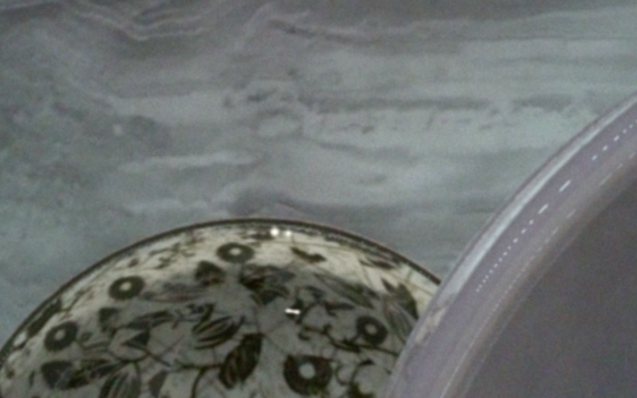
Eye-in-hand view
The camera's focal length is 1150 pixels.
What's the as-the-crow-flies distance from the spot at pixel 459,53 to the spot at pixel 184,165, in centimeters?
~7.1cm
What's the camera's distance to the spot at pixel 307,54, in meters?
Depth: 0.278m.
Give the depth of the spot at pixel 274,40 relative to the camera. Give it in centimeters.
I'd estimate 27.9cm.
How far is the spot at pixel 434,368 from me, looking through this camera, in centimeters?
It's about 8.3cm away.
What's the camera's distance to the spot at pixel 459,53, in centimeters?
It's roughly 27.5cm from the lens.
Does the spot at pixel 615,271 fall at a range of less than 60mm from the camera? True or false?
false
